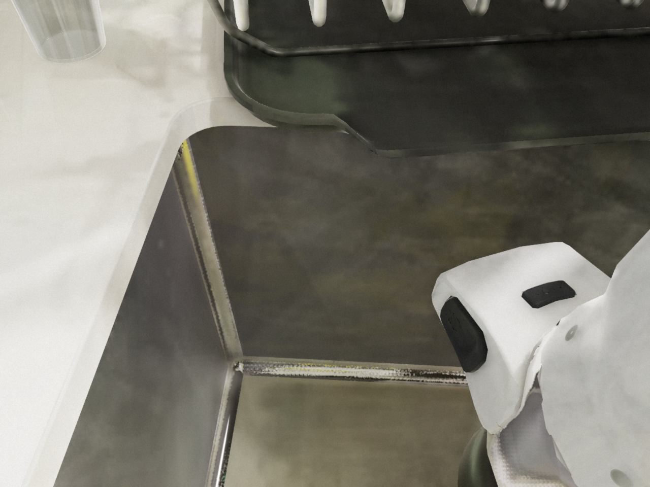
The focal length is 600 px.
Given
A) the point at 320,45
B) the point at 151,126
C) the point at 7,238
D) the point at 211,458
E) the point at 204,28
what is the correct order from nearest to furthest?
the point at 7,238
the point at 151,126
the point at 320,45
the point at 204,28
the point at 211,458

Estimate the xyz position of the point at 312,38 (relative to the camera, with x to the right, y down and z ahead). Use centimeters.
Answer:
(-0.7, -10.9, 31.8)

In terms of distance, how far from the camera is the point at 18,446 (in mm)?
170

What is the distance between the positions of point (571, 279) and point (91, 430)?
0.642 feet

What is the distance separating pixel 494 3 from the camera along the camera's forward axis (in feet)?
1.137

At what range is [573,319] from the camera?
193 mm

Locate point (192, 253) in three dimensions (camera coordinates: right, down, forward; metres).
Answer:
(-0.078, 0.006, 0.353)

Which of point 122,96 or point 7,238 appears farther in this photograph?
point 122,96

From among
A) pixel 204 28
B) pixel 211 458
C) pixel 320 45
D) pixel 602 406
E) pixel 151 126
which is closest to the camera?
pixel 602 406

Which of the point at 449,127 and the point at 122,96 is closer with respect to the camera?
the point at 449,127

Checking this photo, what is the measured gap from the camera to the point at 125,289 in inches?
8.98

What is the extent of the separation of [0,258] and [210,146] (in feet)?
0.413

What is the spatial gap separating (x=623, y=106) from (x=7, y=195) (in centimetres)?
27.2

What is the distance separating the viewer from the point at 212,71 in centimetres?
30.7

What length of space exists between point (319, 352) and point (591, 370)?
0.953ft

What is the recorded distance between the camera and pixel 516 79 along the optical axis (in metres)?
0.291

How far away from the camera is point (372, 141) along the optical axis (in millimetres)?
257

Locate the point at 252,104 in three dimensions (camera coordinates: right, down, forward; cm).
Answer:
(-3.2, -6.1, 26.3)

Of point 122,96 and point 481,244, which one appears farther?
point 481,244

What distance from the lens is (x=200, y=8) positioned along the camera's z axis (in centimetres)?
35.4

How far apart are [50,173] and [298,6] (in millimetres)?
173

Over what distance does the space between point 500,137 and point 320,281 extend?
0.165 meters

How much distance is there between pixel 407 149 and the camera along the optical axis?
10.02 inches
